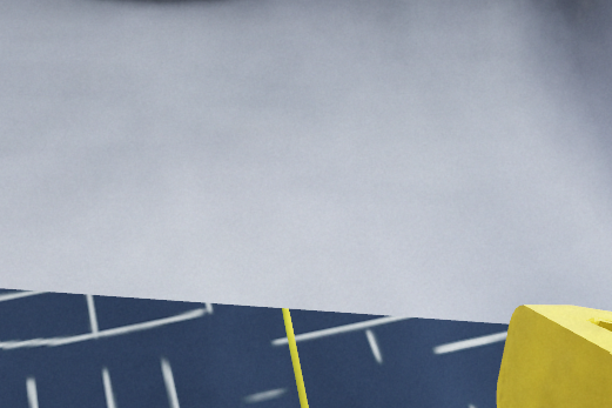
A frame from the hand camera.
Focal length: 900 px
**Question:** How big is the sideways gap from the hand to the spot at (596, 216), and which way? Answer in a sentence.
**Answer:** Centering the tool tip on the spot at (596, 216) calls for a sideways translation of 0.090 m to the right.

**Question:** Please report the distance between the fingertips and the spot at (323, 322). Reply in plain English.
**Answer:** Straight-line range from the fingertips to the spot at (323, 322): 0.094 m.

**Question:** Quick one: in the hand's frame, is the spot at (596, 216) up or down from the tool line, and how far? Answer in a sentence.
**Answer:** For the arm to point straight at the spot at (596, 216), its up/down shift in the gripper frame is 0.034 m down.

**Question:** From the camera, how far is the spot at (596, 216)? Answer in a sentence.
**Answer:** Measured from the camera, the spot at (596, 216) is 0.199 m away.

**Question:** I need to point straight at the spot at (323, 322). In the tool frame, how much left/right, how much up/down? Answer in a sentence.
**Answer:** Aligning the claw with the spot at (323, 322) in the end effector's frame takes 0.029 m to the right and 0.048 m down.

